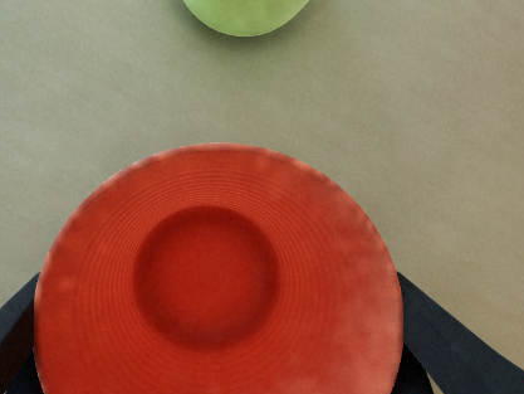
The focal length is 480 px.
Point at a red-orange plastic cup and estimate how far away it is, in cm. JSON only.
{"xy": [248, 314], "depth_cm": 18.3}
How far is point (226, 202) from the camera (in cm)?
15.8
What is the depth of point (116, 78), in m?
0.197
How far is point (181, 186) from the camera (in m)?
0.128
